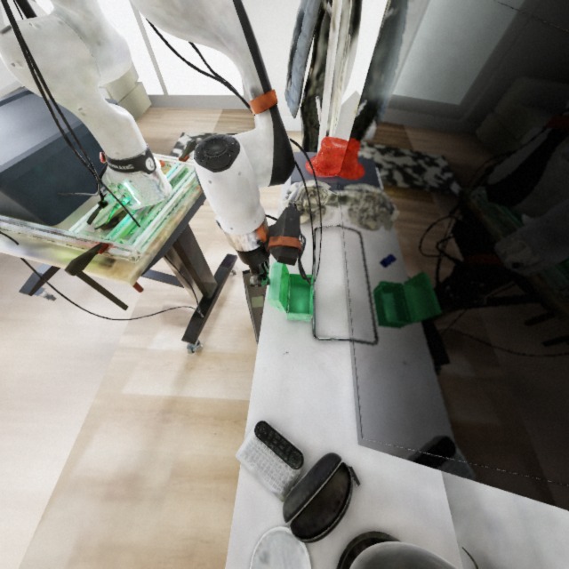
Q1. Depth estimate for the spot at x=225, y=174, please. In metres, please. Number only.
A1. 0.306

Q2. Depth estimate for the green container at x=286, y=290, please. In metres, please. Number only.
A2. 0.661

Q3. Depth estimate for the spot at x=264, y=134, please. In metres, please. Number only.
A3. 0.373

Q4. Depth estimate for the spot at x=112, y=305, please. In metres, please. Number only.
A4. 1.372

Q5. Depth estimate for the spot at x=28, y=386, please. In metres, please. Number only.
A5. 1.125

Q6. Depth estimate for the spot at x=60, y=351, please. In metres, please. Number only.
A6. 1.219

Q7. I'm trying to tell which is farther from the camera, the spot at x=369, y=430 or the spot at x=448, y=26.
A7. spot at x=369, y=430

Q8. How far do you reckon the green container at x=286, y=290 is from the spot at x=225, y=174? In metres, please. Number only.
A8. 0.403

